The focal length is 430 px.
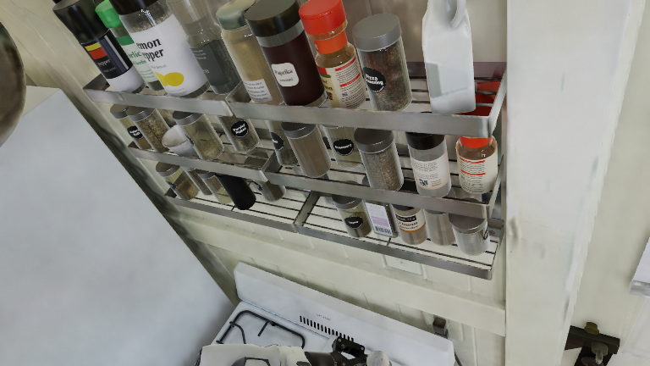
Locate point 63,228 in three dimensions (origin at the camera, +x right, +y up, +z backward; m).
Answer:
(-0.503, -0.087, -0.831)

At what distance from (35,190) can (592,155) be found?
2.822 ft

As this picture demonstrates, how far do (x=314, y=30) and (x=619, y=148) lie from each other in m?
0.437

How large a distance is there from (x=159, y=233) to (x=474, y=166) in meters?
0.797

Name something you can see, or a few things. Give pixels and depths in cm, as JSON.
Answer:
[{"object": "grey lid jar", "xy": [390, 89], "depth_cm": 42.1}, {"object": "white bottle", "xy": [438, 47], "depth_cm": 37.0}]

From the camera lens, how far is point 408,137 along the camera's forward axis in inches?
18.11

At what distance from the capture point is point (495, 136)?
497mm

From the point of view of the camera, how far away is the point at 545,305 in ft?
2.173

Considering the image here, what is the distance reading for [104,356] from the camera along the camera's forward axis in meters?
0.953

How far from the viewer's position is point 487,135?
1.289 feet

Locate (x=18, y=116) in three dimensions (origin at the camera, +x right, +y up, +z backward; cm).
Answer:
(-39.8, 8.6, -56.0)

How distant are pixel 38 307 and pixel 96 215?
19.6 cm

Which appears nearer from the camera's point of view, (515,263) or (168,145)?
(515,263)

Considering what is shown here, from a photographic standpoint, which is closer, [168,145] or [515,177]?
[515,177]

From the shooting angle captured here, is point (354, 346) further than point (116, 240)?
No

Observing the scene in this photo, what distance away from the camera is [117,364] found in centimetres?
98.5

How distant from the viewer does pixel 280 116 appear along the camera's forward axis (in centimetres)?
50.4

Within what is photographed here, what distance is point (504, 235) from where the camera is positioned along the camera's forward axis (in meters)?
0.620
